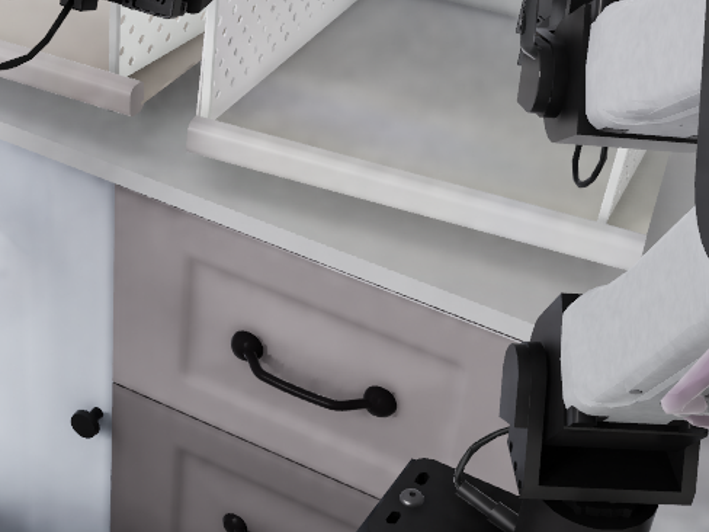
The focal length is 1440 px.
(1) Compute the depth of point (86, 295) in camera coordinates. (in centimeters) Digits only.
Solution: 122
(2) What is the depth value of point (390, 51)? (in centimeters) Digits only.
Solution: 128
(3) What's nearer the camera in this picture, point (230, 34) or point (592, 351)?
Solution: point (592, 351)
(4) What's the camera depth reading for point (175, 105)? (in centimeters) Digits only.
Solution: 121
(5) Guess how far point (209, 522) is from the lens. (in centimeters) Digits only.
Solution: 128
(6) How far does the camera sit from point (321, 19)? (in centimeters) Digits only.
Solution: 130
